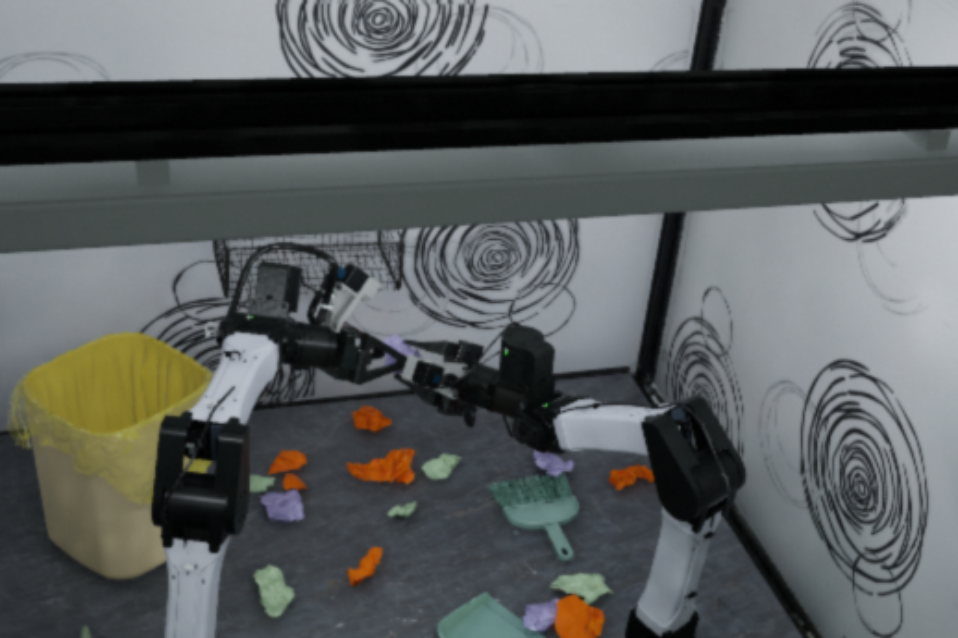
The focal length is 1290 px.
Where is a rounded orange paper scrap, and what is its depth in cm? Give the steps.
Location: (574, 629)
Edge pixels: (556, 611), (597, 636)
Apparent span = √((597 − 556)² + (636 − 611)²) = 48 px
Physical span ≈ 6.7 cm
Depth = focal length × physical span ÷ apparent span = 1290 × 6.7 ÷ 48 = 180.1 cm
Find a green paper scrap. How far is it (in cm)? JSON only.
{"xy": [276, 590], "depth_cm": 180.0}
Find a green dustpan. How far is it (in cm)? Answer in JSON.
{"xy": [476, 625], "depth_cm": 180.7}
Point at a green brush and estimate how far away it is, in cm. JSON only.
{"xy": [553, 518], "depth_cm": 201.0}
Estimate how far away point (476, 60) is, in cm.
203.1
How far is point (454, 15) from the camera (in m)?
1.979
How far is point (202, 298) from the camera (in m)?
2.101
